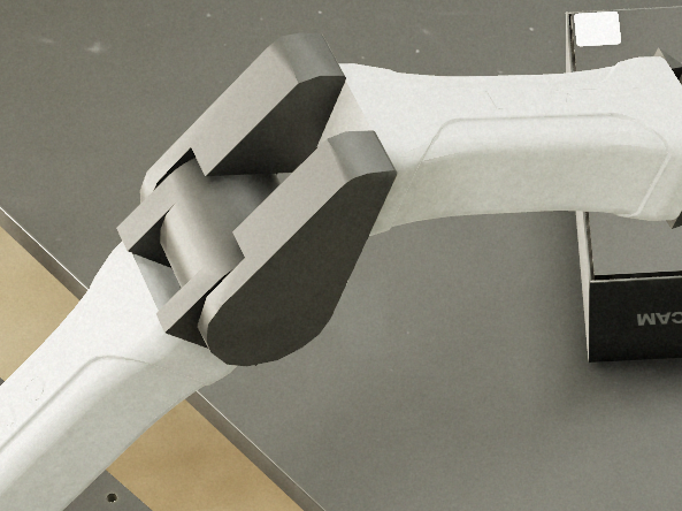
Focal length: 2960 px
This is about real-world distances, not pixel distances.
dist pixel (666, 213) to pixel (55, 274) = 48cm.
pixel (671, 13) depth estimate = 173cm.
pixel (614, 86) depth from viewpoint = 138cm.
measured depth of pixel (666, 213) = 140cm.
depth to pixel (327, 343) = 169cm.
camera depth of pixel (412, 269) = 172cm.
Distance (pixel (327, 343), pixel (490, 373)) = 10cm.
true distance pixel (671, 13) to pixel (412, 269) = 21cm.
